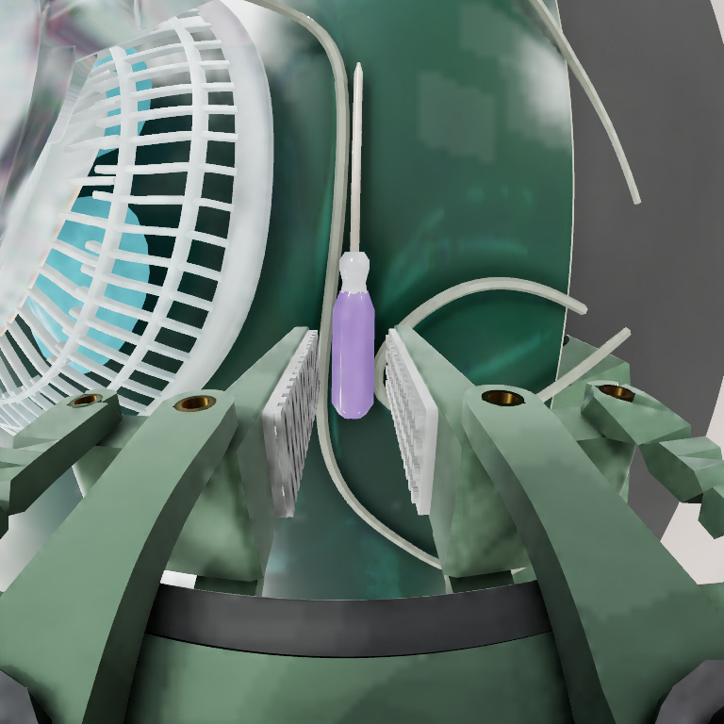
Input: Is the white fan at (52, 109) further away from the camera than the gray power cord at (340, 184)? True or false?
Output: False
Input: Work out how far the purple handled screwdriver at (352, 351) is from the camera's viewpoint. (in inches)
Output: About 5.3 inches
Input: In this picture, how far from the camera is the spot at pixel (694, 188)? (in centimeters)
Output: About 78.2 centimeters
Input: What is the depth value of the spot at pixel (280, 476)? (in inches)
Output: About 2.4 inches
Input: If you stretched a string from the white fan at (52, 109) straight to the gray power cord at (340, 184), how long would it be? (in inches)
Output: About 3.9 inches
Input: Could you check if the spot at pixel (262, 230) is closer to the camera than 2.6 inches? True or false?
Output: False
